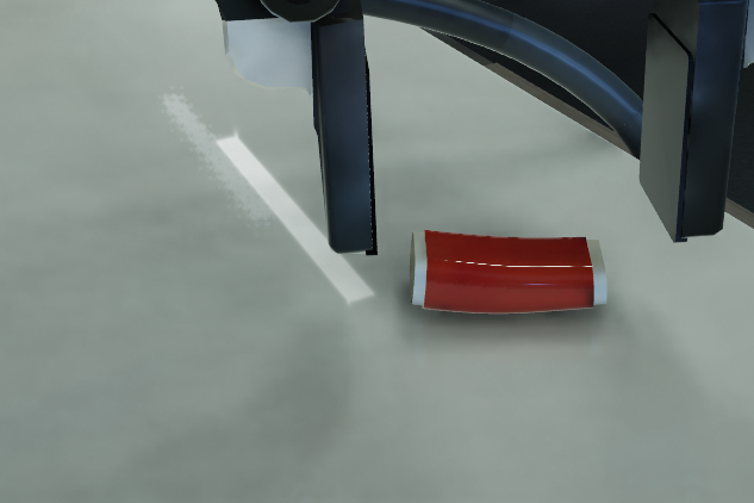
How long is it, the small red block near (459,269)? [inches]
approx. 1.2 inches
Find the depth of the small red block near (459,269). [inches]
approx. 6.4 inches
Tell me the distance between the camera and the power cord near (441,18). [inches]
approx. 8.2 inches
